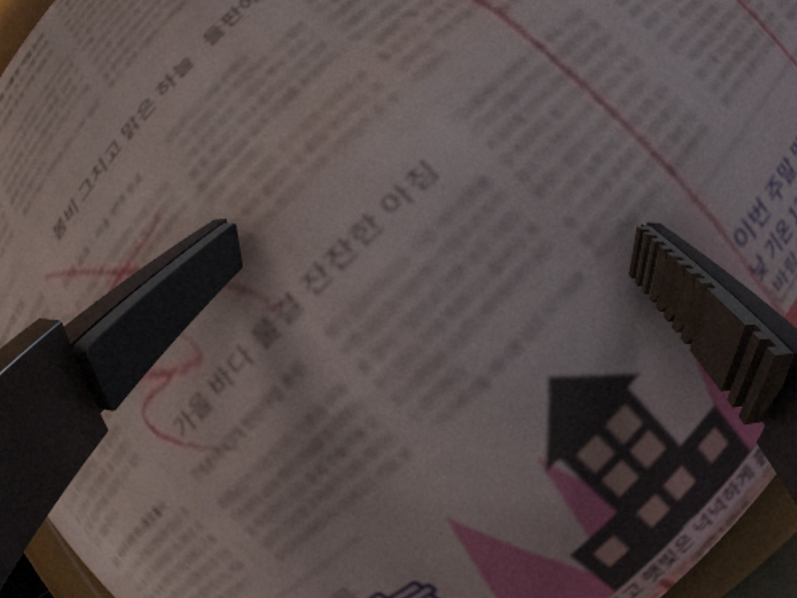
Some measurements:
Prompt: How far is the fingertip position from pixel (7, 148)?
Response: It's 0.172 meters.

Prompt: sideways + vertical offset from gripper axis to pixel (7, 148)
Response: Shift 0.167 meters left and 0.032 meters up.

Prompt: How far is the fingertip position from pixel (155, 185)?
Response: It's 0.083 meters.

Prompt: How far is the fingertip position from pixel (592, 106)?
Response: It's 0.056 meters.

